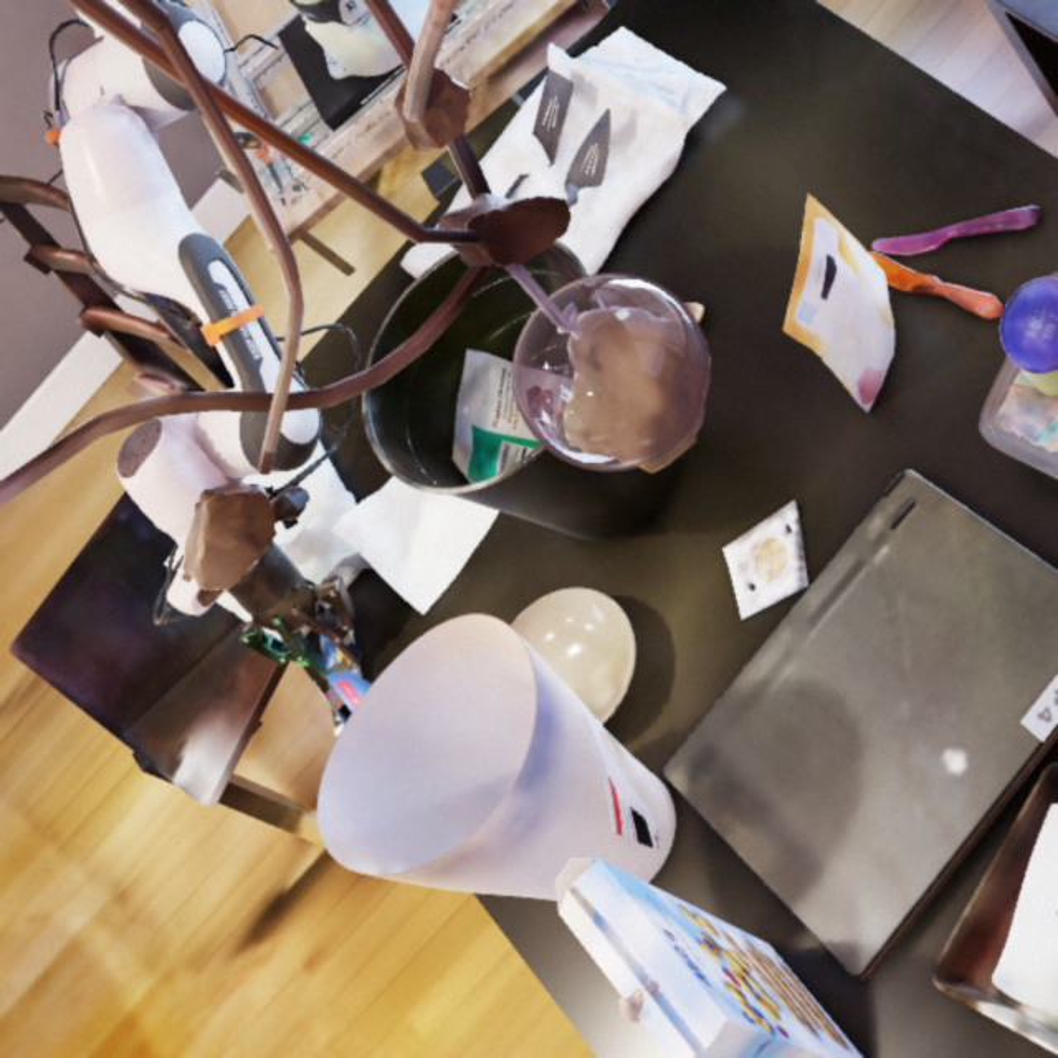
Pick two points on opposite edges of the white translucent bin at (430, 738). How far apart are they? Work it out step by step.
Physical size ≈ 22.7 cm
Edge pixels: (405, 882), (586, 708)
Apparent size = √((586 - 405)² + (882 - 708)²) = 251 px
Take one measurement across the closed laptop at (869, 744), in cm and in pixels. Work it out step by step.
Physical size ≈ 39.2 cm
Edge pixels: (762, 879), (1026, 549)
Apparent size = √((1026 - 762)² + (879 - 549)²) = 423 px
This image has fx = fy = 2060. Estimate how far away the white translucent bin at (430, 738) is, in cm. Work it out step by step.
Distance from the camera = focal length × physical size / apparent size = 2060 × 22.7 / 251 = 186.3 cm
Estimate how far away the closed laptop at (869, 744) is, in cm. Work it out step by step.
Distance from the camera = focal length × physical size / apparent size = 2060 × 39.2 / 423 = 190.9 cm
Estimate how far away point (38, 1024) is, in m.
3.404
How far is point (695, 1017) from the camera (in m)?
1.589
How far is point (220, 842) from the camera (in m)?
3.340
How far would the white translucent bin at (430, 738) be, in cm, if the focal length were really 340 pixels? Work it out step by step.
Distance from the camera = focal length × physical size / apparent size = 340 × 22.7 / 251 = 30.7 cm
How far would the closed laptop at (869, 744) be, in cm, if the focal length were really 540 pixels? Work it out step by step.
Distance from the camera = focal length × physical size / apparent size = 540 × 39.2 / 423 = 50.0 cm
